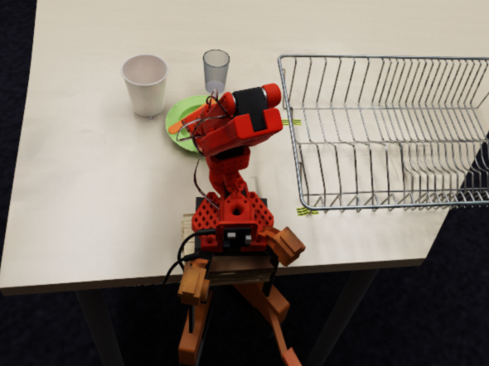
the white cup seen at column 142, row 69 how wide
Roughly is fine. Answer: 6 centimetres.
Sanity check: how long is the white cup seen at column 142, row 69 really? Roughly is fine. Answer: 10 centimetres.
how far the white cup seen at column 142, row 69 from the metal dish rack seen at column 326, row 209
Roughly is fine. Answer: 40 centimetres.
